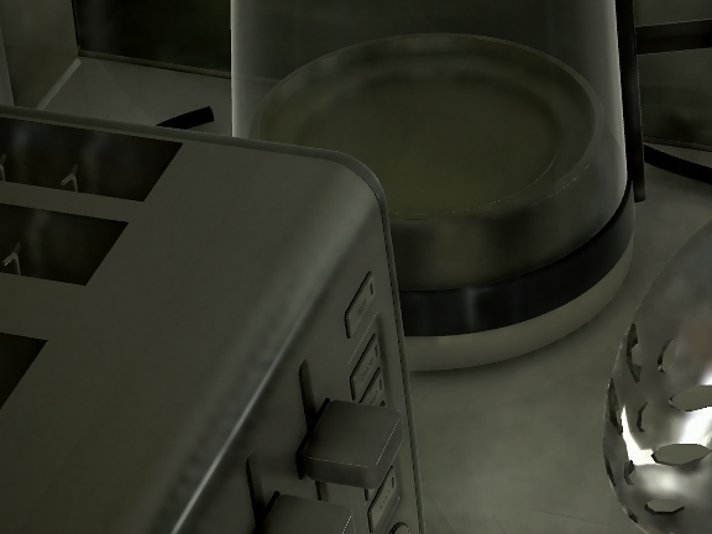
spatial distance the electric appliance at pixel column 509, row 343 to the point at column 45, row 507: 39.7 cm
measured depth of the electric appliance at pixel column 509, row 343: 123.2 cm
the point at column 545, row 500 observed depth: 116.6 cm
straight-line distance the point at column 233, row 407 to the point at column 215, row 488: 2.9 cm
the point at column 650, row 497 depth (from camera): 73.7 cm
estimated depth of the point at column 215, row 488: 89.4 cm
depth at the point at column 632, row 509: 74.5 cm
